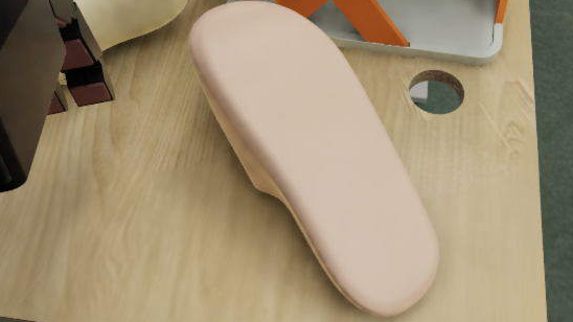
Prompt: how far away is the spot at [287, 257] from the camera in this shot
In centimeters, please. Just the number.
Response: 46.3

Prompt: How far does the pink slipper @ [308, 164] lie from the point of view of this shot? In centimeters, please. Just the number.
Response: 41.8

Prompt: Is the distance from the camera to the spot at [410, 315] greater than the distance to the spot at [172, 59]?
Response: no

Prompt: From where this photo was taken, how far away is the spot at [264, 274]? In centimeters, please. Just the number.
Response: 45.7

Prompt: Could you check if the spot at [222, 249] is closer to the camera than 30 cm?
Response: no

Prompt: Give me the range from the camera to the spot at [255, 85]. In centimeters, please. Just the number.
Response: 42.3

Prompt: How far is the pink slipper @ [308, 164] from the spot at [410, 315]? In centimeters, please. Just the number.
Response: 13.4

